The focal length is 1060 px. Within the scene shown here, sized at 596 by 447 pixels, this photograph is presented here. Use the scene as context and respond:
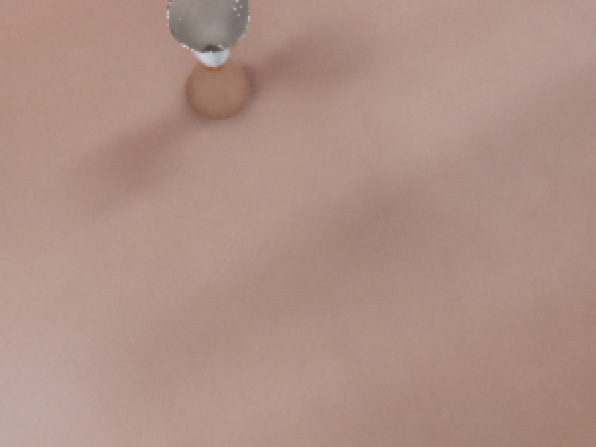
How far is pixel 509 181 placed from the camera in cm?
70.0

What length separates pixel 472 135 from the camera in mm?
707

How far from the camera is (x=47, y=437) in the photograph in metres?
0.65

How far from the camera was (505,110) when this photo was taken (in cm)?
71.2

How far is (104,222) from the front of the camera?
0.69 meters

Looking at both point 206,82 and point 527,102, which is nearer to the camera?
point 206,82

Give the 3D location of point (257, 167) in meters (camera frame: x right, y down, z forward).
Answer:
(-0.027, -0.037, 0.697)

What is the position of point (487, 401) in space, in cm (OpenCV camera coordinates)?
(11.8, 11.1, 66.3)

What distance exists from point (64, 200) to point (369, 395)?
0.769 ft

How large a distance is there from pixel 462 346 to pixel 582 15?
0.24m

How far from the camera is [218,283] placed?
0.68 metres

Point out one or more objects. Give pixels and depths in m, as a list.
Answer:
- double ended jigger [200,3]: 0.621 m

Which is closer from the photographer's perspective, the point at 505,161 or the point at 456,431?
the point at 456,431

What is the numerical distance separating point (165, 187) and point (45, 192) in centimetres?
7.9

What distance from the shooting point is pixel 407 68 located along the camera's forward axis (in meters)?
0.72

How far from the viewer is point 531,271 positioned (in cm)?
68.5

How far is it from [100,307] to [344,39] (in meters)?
0.24
